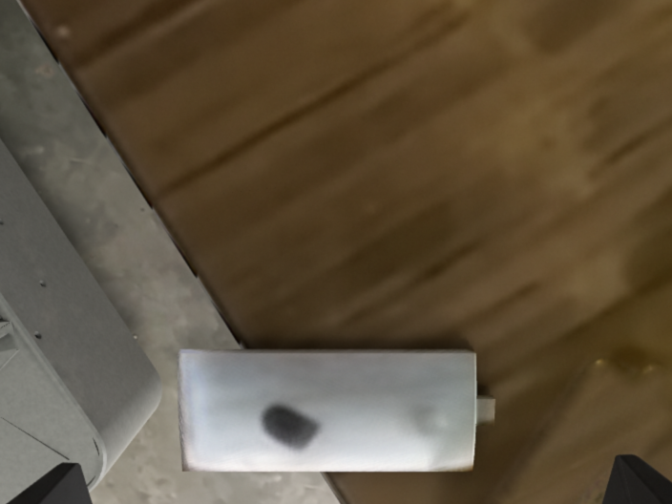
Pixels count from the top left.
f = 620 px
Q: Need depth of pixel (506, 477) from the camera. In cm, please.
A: 13.9 cm
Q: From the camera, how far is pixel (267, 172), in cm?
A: 13.0 cm
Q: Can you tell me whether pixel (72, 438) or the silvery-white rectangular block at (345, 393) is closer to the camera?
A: the silvery-white rectangular block at (345, 393)
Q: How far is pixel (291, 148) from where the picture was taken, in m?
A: 0.129 m
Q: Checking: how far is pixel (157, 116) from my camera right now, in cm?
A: 12.9 cm
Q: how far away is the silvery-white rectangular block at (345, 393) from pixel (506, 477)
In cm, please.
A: 4.3 cm
